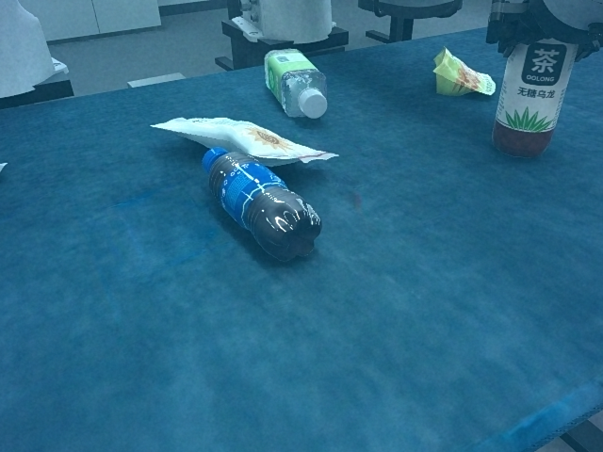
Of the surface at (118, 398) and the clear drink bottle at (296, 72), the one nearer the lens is the surface at (118, 398).
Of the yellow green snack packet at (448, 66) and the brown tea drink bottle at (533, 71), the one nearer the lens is the brown tea drink bottle.
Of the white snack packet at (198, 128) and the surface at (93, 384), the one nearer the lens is the surface at (93, 384).
